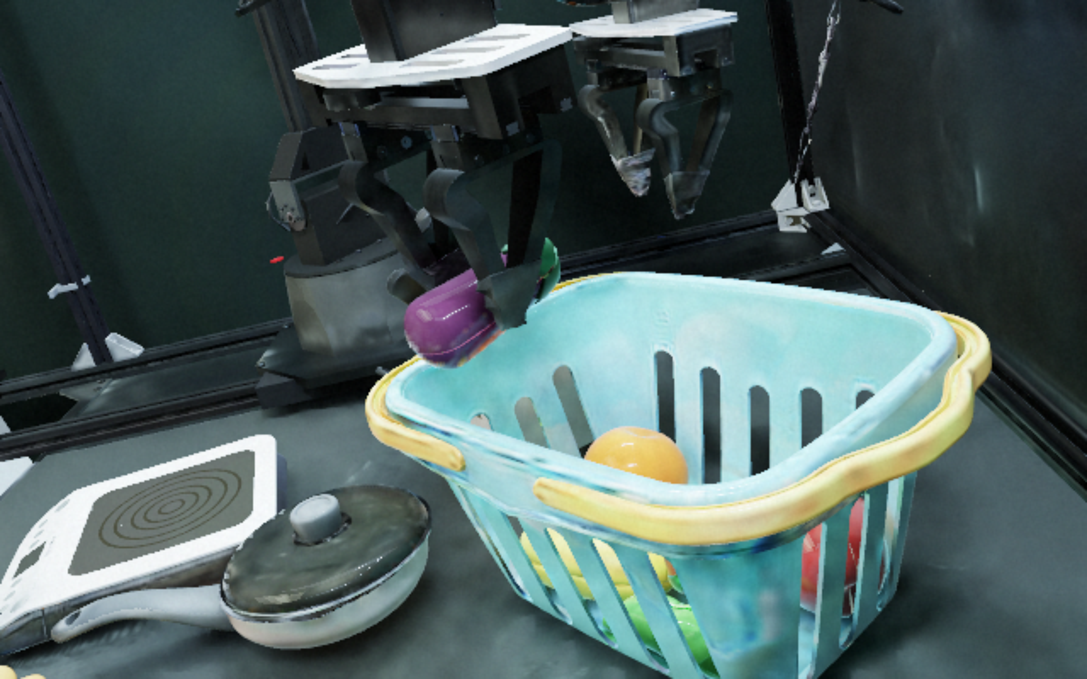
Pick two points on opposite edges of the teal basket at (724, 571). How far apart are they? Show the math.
Actual size ≈ 24.8 cm
Opposite edges: (375, 437), (911, 504)
Apparent size = sqrt((911 - 375)^2 + (504 - 437)^2) = 540 px
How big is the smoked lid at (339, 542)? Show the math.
Actual size ≈ 11.8 cm
Opposite edges: (222, 601), (424, 500)
Apparent size = sqrt((424 - 222)^2 + (601 - 500)^2) = 226 px
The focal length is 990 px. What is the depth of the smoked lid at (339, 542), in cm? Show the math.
Depth = focal length * actual size / apparent size = 990 * 11.8 / 226 = 51.7 cm
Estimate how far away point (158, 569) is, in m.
0.576
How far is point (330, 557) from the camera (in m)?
0.515
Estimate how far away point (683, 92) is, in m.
0.565
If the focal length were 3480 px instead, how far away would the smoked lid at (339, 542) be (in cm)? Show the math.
Depth = focal length * actual size / apparent size = 3480 * 11.8 / 226 = 181.7 cm
